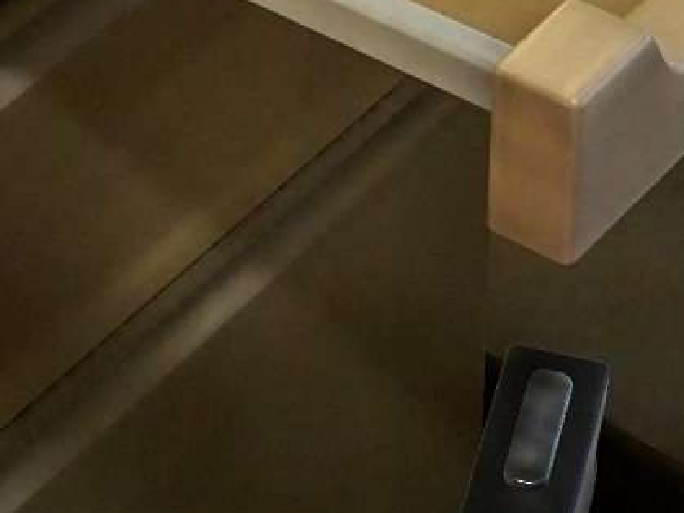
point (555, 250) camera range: 22.7 inches.
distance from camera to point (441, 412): 48.2 inches.
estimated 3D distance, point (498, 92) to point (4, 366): 16.6 inches.
